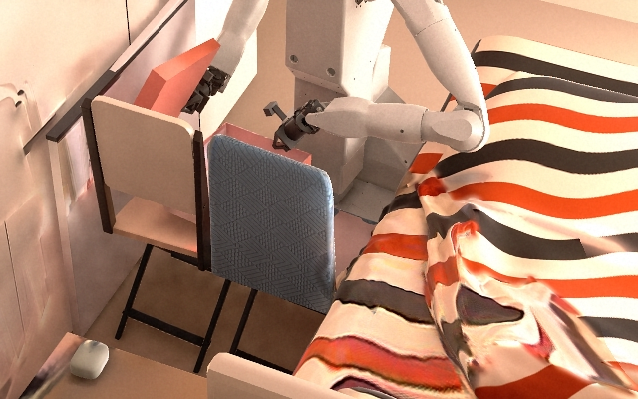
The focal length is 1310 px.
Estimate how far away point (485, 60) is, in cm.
415.0
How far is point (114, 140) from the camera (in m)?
3.436
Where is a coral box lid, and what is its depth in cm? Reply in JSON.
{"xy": [180, 76], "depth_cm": 359.1}
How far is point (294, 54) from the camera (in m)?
3.713
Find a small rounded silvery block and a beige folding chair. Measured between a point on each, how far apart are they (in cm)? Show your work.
Small rounded silvery block: pixel (95, 362), depth: about 299.8 cm
Beige folding chair: pixel (147, 162), depth: about 343.9 cm
Offset across the image: about 47.5 cm
Depth offset = 343.9 - 299.8 = 44.1 cm
Total distance = sqrt(offset across the image^2 + depth offset^2) = sqrt(47.5^2 + 44.1^2) = 64.8 cm
